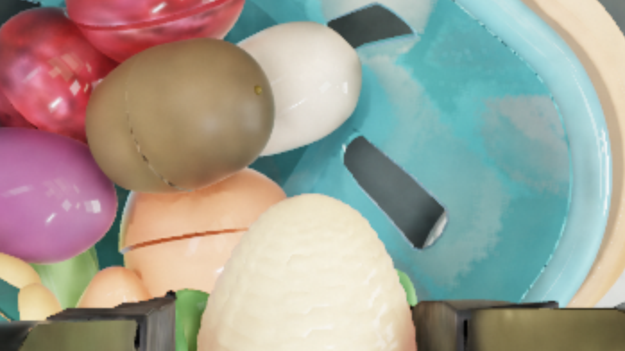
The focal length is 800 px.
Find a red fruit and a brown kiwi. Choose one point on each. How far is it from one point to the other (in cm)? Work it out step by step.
Red fruit: pixel (163, 0), depth ≈ 23.7 cm
Brown kiwi: pixel (165, 136), depth ≈ 22.0 cm
Offset in the image plane ≈ 3.9 cm
Depth offset = 23.7 - 22.0 = 1.7 cm
Total distance = √(offset in the image plane² + depth offset²) = √(3.9² + 1.7²) = 4.3 cm
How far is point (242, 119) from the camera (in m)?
0.220
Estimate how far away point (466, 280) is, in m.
0.198
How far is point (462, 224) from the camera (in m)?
0.212
